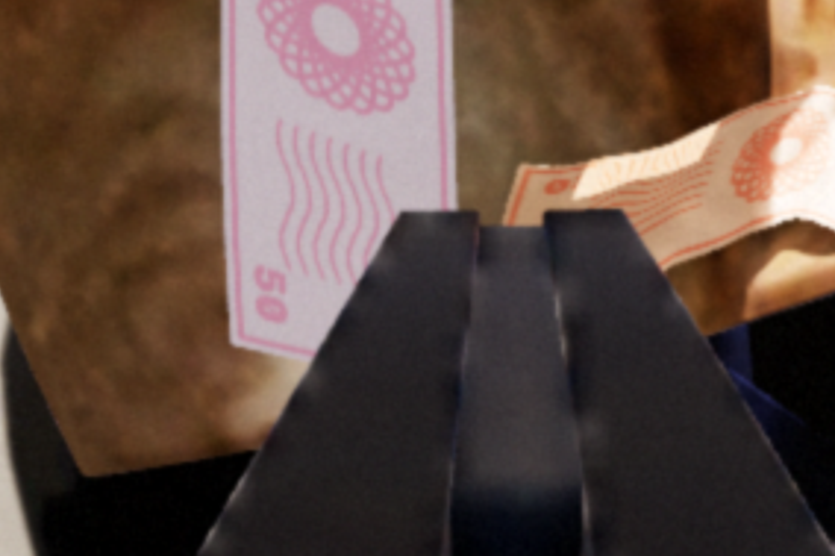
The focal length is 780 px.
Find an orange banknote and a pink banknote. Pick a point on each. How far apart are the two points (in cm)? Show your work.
Orange banknote: pixel (718, 166), depth ≈ 22.2 cm
Pink banknote: pixel (374, 10), depth ≈ 21.6 cm
Difference across the image ≈ 11.0 cm
Depth difference = 22.2 − 21.6 = 0.6 cm
Total distance = √(difference across the image² + depth difference²) = √(11.0² + 0.6²) = 11.0 cm
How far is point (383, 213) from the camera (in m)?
0.224
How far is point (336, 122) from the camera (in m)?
0.220
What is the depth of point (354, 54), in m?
0.218
